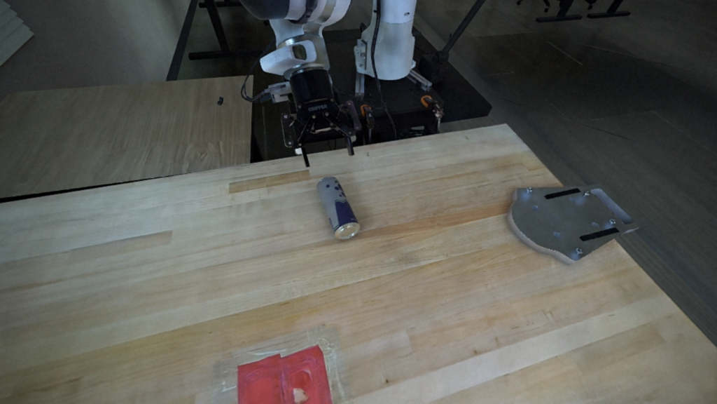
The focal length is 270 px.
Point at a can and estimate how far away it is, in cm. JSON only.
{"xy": [344, 228], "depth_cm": 50.9}
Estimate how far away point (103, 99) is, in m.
0.82
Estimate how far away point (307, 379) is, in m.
0.40
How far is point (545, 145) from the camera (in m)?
1.89
